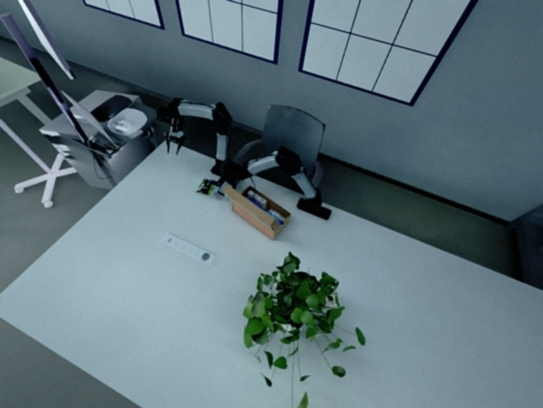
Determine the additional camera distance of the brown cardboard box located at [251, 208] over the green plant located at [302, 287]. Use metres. 0.21
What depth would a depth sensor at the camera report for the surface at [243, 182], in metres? 1.53
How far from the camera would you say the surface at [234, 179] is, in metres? 1.33
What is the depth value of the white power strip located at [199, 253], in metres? 1.25
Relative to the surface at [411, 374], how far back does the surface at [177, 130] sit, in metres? 0.23
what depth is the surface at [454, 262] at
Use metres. 1.34
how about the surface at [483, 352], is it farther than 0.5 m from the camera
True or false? True.
